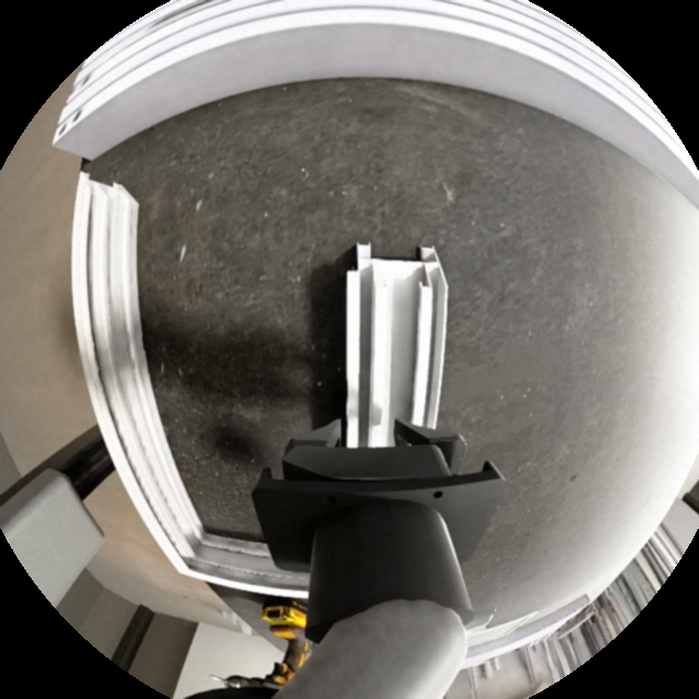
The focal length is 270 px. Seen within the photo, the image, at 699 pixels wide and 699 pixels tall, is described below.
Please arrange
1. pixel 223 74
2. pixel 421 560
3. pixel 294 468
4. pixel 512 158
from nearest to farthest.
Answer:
pixel 421 560 → pixel 294 468 → pixel 223 74 → pixel 512 158

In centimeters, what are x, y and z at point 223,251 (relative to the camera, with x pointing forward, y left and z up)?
(21.0, 11.1, 8.6)

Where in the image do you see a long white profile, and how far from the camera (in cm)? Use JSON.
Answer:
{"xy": [380, 49], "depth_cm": 12.7}

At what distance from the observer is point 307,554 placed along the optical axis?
9.8cm

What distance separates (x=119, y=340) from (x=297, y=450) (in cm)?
23.8

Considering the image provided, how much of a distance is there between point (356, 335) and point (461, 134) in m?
0.22

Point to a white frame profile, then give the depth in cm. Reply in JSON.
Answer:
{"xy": [154, 473], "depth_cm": 23.7}

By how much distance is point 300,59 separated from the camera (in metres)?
0.14

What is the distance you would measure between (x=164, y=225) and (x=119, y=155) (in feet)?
0.47

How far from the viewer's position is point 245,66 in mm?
131

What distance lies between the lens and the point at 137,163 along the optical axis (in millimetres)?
181

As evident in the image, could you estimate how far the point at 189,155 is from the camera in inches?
7.29

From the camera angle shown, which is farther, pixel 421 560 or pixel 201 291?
pixel 201 291

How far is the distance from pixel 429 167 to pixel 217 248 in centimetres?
20.0

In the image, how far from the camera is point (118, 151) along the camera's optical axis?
174 millimetres

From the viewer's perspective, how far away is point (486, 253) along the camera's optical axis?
21.0cm

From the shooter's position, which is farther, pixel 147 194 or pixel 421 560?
pixel 147 194

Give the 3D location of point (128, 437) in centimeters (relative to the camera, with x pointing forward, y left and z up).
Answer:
(19.3, 21.8, -8.7)

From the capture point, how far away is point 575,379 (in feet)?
0.78
